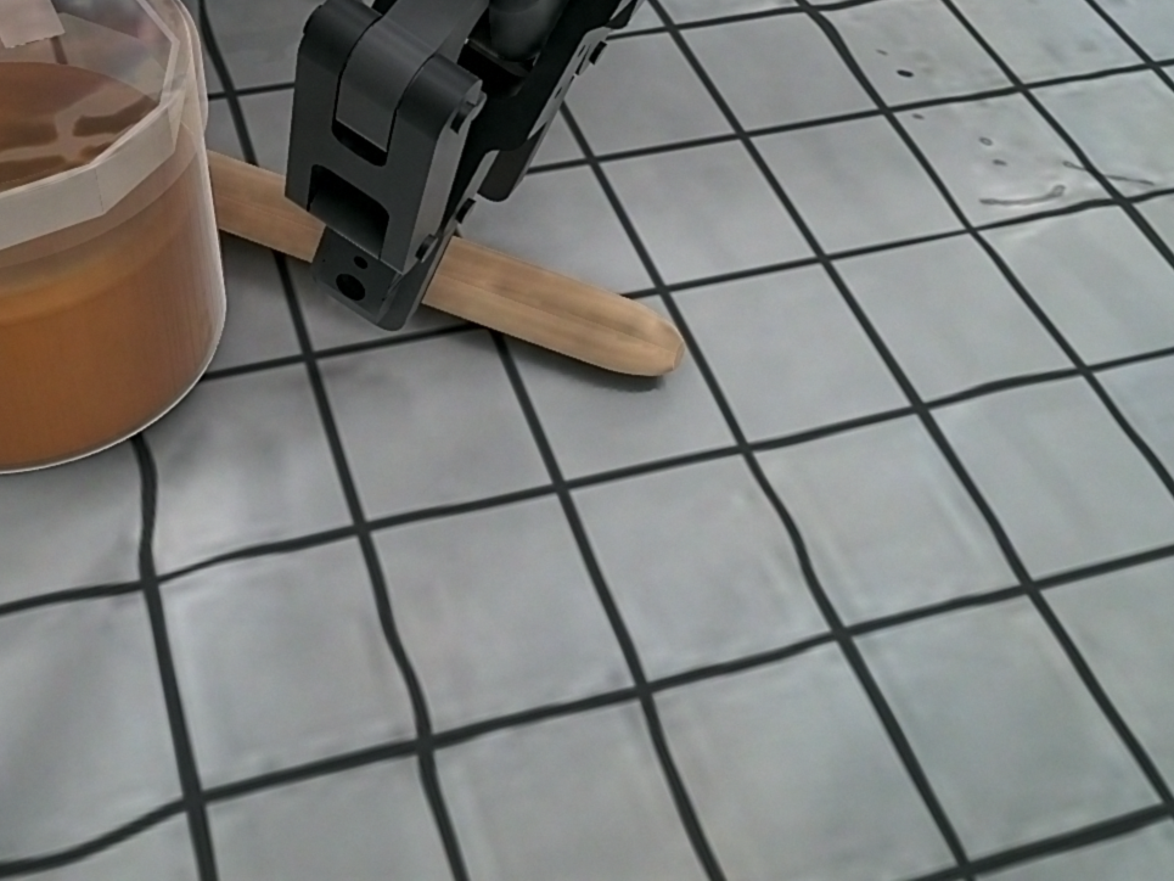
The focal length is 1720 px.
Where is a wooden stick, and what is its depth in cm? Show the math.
Location: (580, 310)
Opposite edges: (545, 347), (570, 277)
Apparent span = √((570 - 545)² + (347 - 277)²) = 74 px
True span ≈ 1.5 cm
Depth = focal length · true span / apparent span = 1720 · 1.5 / 74 = 34.9 cm
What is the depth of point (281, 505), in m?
0.322
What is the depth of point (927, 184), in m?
0.403
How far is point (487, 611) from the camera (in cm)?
30.6
